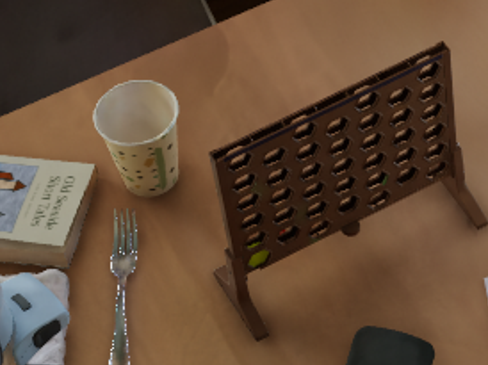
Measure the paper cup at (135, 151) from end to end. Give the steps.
Actual size ≈ 12.5 cm
Opposite edges: (135, 80), (135, 194)
Size in pixels = 194 - 80 = 114 px
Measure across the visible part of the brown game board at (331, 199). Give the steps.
Actual size ≈ 26.4 cm
Opposite edges: (224, 251), (455, 141)
Size in pixels = sqrt((455 - 224)^2 + (251 - 141)^2) = 256 px
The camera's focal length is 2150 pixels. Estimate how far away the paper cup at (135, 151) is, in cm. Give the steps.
Distance from the camera = focal length * actual size / size in pixels = 2150 * 12.5 / 114 = 235.7 cm
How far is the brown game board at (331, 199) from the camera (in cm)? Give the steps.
Distance from the camera = focal length * actual size / size in pixels = 2150 * 26.4 / 256 = 221.7 cm
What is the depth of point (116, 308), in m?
2.21
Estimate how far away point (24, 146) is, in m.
2.37
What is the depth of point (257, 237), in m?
2.16
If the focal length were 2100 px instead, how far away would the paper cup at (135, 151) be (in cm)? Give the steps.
Distance from the camera = focal length * actual size / size in pixels = 2100 * 12.5 / 114 = 230.3 cm
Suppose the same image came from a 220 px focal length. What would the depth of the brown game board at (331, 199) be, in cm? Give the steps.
Distance from the camera = focal length * actual size / size in pixels = 220 * 26.4 / 256 = 22.7 cm
